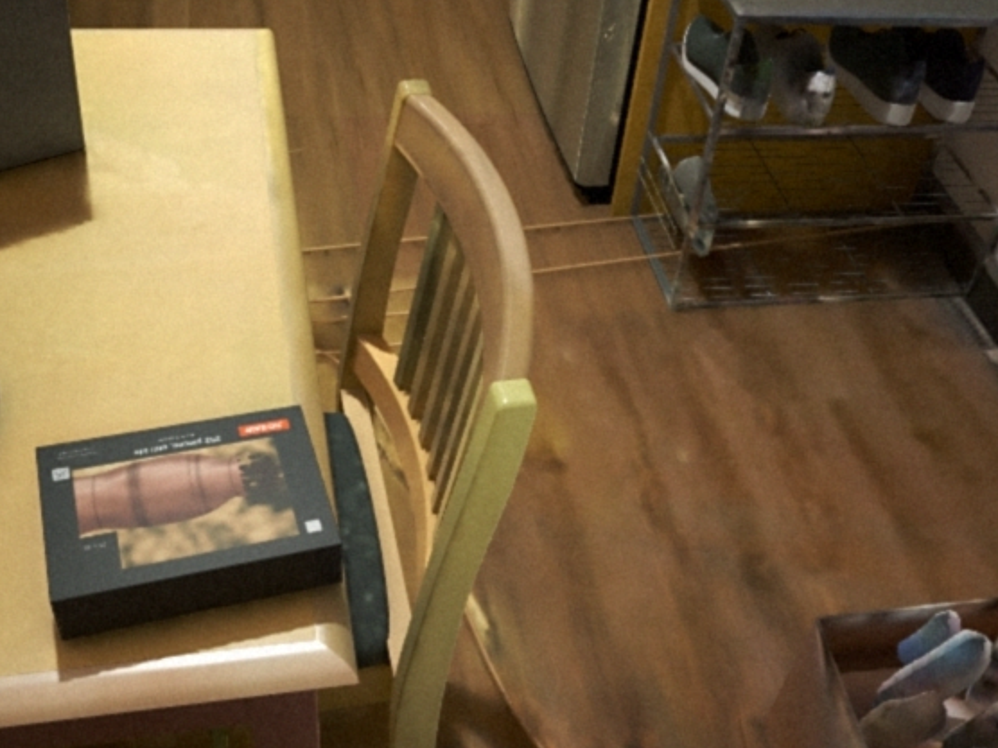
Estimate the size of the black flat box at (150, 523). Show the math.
Real span ~ 19.4 cm
Edges: (45, 545), (326, 489)
Apparent span = sqrt((326 - 45)**2 + (545 - 489)**2) = 287 px
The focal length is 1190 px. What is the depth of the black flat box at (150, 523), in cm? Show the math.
Depth = focal length * real span / apparent span = 1190 * 19.4 / 287 = 80.4 cm
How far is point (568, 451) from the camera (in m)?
2.07
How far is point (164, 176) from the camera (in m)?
1.20
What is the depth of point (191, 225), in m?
1.15
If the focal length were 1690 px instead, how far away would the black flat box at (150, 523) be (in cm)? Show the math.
Depth = focal length * real span / apparent span = 1690 * 19.4 / 287 = 114.2 cm
